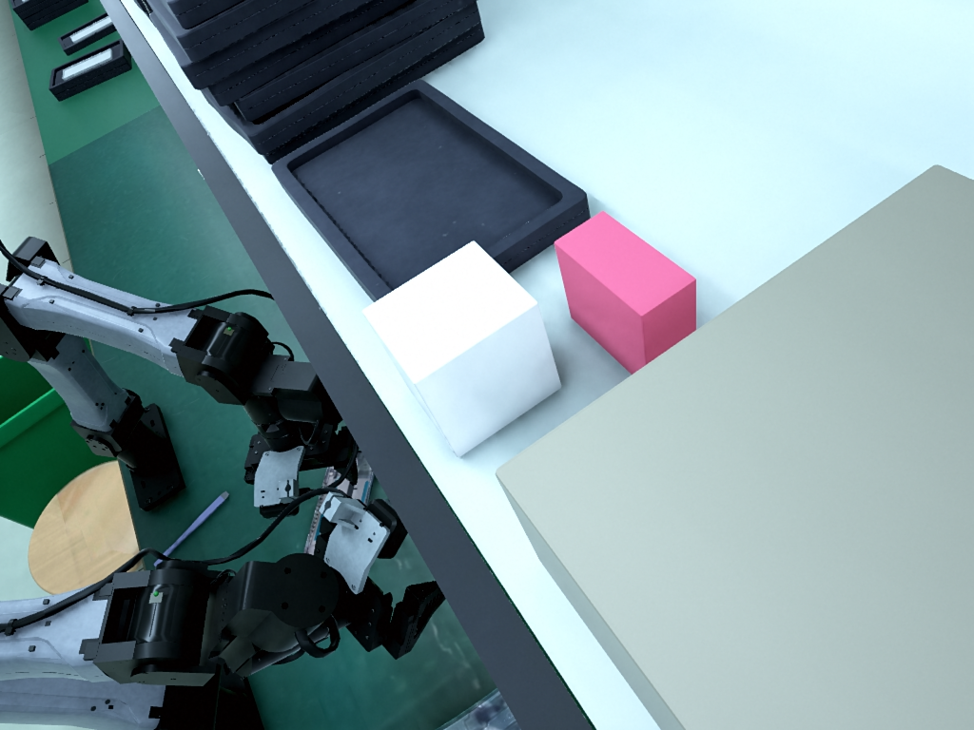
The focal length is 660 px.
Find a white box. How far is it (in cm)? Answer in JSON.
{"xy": [481, 373], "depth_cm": 33.7}
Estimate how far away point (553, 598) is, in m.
0.32
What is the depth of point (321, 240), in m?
0.53
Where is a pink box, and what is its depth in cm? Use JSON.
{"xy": [620, 269], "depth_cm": 33.9}
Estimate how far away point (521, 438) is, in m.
0.37
